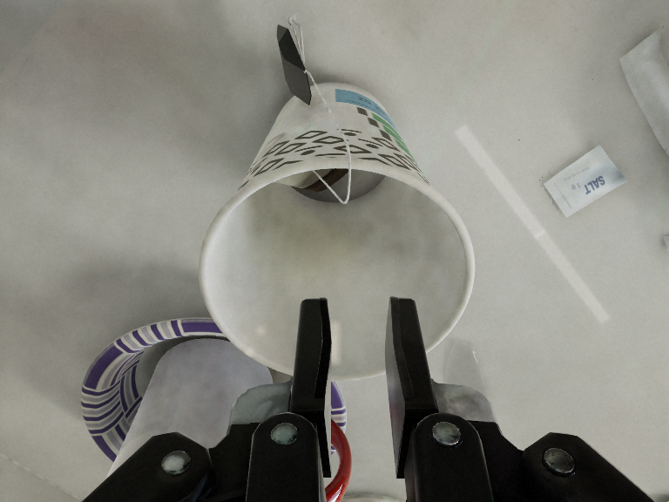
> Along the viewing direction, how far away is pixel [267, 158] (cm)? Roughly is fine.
20cm
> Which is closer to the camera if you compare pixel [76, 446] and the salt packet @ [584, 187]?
the salt packet @ [584, 187]
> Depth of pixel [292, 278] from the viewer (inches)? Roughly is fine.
10in
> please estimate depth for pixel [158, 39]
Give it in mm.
262mm
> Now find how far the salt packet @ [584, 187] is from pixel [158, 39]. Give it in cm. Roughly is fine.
22cm
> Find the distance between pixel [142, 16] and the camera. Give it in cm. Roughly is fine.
26cm
